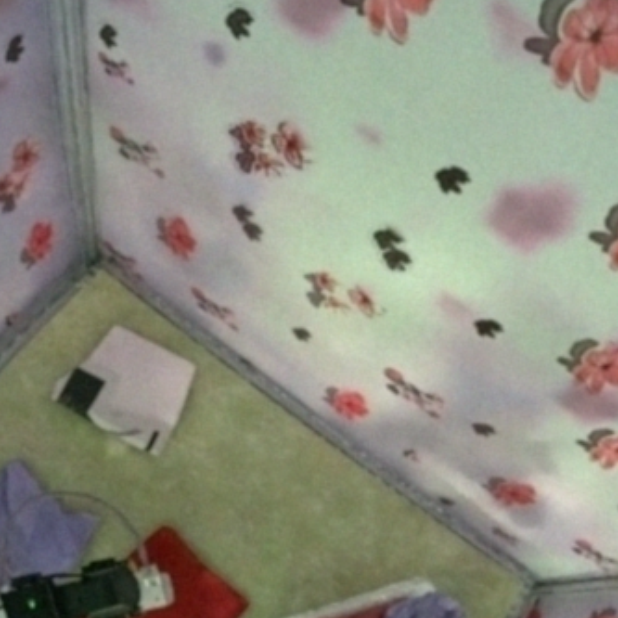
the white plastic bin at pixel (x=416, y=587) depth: 100.8 cm
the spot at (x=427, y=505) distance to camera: 117.7 cm
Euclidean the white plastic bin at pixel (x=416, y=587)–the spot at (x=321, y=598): 17.5 cm
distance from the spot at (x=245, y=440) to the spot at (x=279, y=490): 11.4 cm
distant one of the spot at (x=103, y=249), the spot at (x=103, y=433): the spot at (x=103, y=249)
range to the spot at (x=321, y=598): 104.4 cm
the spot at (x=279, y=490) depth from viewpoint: 111.3 cm
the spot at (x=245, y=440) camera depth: 113.8 cm
